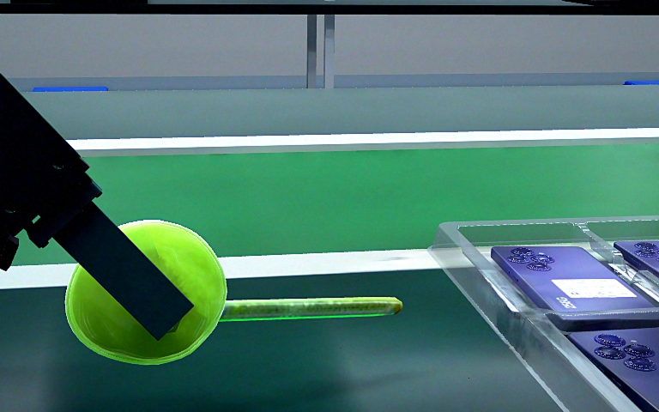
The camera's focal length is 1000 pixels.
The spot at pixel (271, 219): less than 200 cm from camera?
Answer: Yes.
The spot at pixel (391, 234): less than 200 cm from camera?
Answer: Yes.
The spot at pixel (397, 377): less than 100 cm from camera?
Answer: Yes.
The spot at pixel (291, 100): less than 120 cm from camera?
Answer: No.
